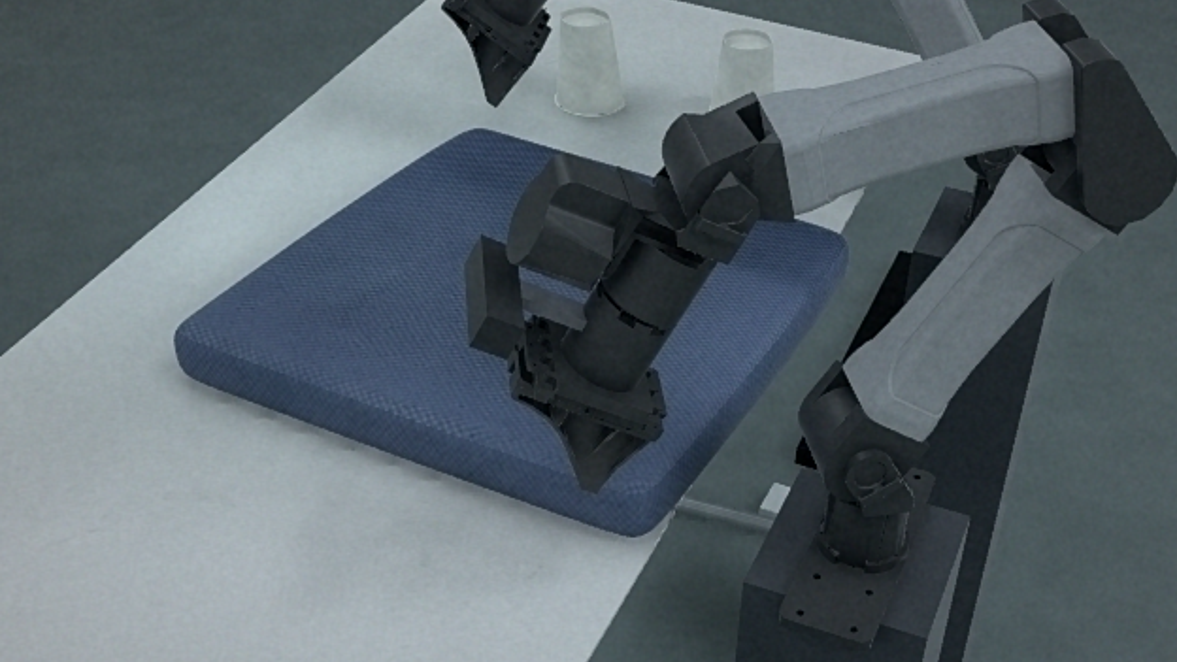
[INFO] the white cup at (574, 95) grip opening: 6 centimeters.
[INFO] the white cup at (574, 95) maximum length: 12 centimeters.
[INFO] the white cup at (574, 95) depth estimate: 159 centimeters.
